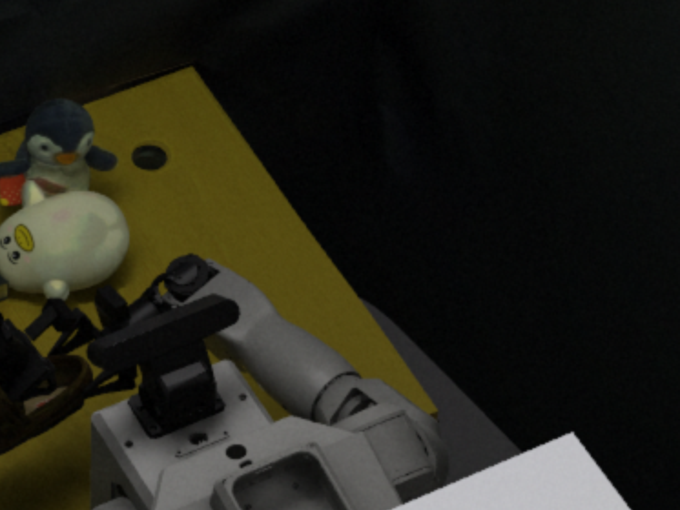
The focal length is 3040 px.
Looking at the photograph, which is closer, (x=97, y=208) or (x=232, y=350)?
(x=232, y=350)

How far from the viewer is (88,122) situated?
14.867 feet

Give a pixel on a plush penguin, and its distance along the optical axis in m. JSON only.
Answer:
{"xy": [72, 128], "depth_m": 4.510}

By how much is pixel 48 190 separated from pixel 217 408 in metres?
1.17

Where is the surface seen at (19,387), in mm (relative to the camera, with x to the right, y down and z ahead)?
(-424, 175, 4018)

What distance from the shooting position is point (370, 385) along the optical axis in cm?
404.2

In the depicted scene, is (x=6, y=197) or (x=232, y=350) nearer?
(x=232, y=350)

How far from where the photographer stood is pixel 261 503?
329.2cm

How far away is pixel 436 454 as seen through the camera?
3732mm

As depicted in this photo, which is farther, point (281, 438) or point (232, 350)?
point (232, 350)

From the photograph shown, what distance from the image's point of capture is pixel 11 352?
3.99m

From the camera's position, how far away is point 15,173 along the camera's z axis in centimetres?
456.6

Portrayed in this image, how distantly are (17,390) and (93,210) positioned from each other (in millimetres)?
573

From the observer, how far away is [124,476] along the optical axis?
3431 millimetres

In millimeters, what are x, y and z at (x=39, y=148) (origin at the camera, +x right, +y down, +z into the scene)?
(-448, -159, 4519)

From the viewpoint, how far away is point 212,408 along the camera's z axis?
11.367ft

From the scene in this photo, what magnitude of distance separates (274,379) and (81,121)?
634mm

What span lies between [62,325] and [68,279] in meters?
0.49

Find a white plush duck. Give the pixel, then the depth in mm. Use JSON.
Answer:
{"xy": [35, 252], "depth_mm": 4500}
